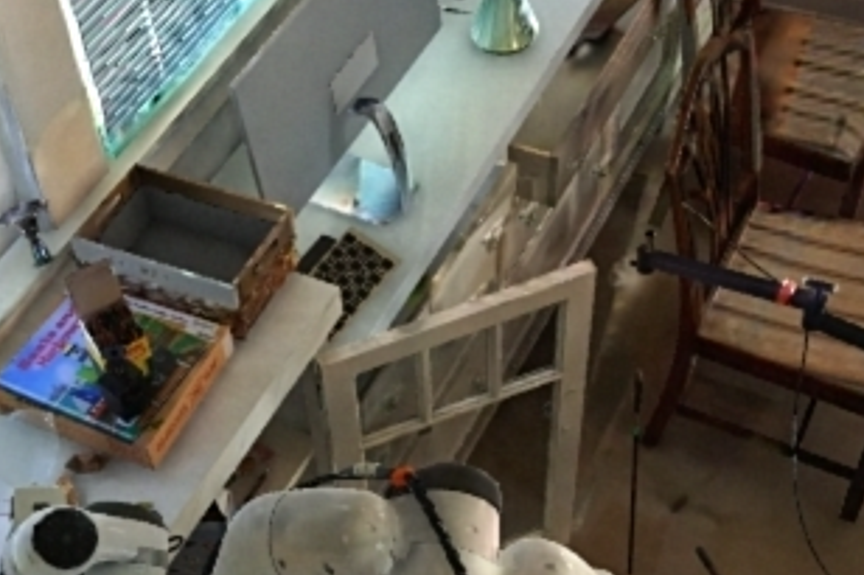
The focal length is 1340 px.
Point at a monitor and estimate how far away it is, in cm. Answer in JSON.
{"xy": [307, 93], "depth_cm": 232.0}
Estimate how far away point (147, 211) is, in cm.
225.3
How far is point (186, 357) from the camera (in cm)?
200.2
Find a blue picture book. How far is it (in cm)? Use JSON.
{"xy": [68, 363], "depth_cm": 202.3}
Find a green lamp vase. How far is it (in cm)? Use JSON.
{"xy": [495, 18], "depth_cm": 271.5}
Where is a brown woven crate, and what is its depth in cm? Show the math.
Position in the image: (200, 251)
Edge pixels: (98, 206), (286, 283)
Span in the image = sqrt((286 - 98)^2 + (283 - 206)^2) = 203 px
Physical span ≈ 32.4 cm
Distance = focal length * physical span / span in the image = 1340 * 32.4 / 203 = 213.9 cm
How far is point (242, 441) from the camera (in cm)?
201.3
